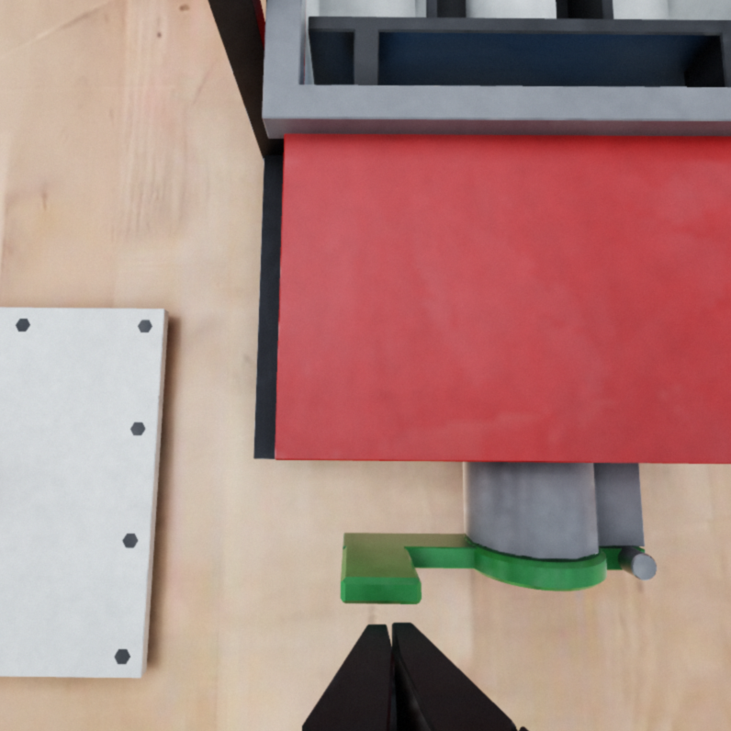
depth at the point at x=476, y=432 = 8.6 cm
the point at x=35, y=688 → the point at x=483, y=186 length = 22.2 cm
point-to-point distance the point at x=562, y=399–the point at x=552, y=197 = 4.5 cm
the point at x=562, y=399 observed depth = 8.7 cm
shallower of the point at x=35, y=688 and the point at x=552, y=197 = The point at x=552, y=197
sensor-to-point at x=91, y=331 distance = 15.2 cm
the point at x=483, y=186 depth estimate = 9.3 cm
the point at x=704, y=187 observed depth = 9.4 cm
